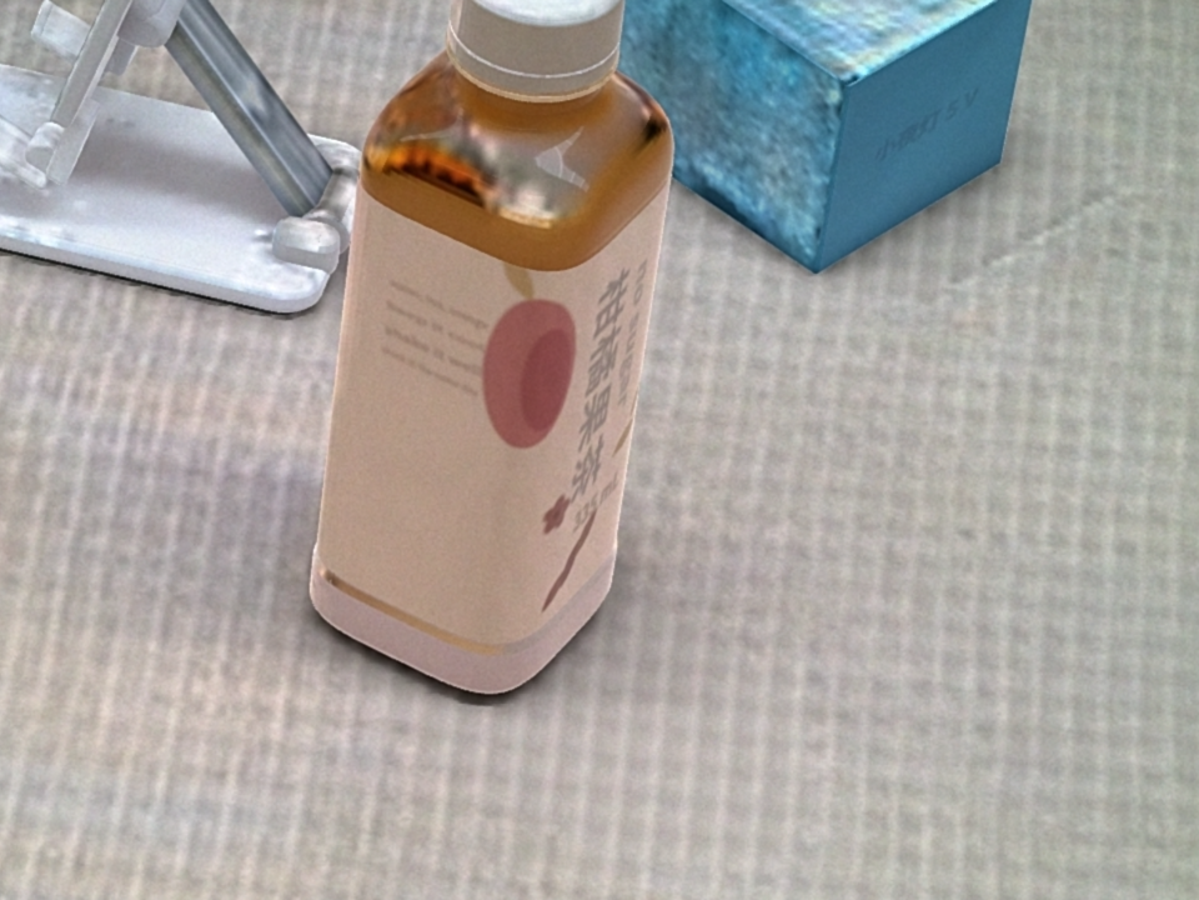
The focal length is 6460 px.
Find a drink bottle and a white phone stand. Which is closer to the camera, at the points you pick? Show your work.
Drink bottle: pixel (561, 219), depth ~ 142.1 cm
White phone stand: pixel (10, 190), depth ~ 162.8 cm
Comparison: 142.1 < 162.8
Answer: drink bottle
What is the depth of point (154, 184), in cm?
163.5
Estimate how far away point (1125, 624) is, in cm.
155.5
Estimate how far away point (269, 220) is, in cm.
162.9
